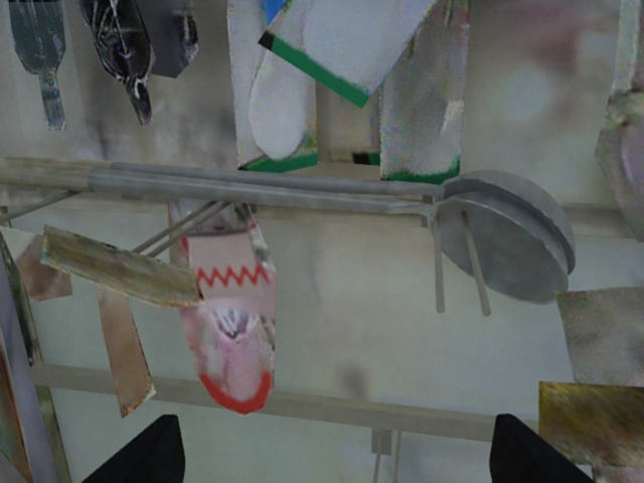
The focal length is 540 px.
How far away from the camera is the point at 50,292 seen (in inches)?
20.20

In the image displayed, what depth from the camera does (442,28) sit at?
43.9cm

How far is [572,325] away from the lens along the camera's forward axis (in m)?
0.369

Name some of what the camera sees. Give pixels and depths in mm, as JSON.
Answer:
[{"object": "long-handled utensil", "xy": [518, 239], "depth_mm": 474}, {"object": "tan tag", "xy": [133, 393], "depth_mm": 571}]

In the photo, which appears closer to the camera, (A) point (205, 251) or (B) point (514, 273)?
(B) point (514, 273)

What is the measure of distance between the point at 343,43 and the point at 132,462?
0.324 metres

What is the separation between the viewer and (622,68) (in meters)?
0.407

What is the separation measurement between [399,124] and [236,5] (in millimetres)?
169

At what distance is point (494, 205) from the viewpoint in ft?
1.310

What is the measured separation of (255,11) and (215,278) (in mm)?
242

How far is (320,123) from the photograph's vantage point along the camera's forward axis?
1.648 ft

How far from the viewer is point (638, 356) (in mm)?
349

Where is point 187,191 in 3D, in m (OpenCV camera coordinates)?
(-0.118, -0.044, 0.478)

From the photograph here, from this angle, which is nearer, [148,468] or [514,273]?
[148,468]

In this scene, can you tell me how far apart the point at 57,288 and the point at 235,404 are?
204 millimetres

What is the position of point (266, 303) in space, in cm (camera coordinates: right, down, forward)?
(-5.3, 5.9, 52.1)

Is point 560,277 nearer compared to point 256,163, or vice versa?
point 560,277

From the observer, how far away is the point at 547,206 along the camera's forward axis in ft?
1.304
